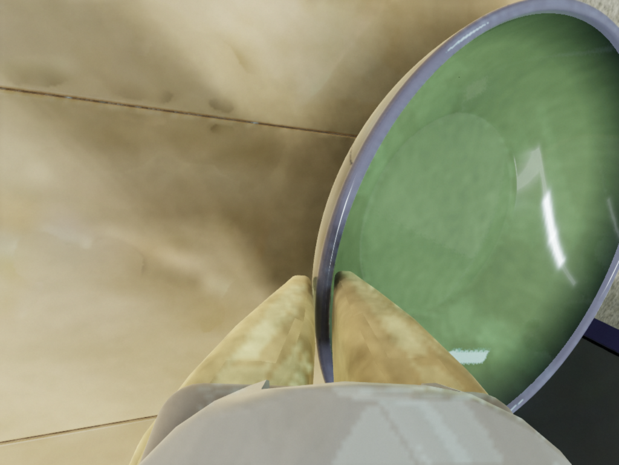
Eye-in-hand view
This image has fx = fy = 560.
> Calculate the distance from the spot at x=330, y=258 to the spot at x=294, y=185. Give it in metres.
~0.096m.
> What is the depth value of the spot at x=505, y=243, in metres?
~0.317m.
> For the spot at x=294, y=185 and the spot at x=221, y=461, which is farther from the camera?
The spot at x=294, y=185.
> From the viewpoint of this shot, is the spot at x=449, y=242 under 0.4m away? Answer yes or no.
Yes.
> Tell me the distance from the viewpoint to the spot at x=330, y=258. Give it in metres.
~0.189m.
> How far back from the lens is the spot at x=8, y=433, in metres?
~0.243m.
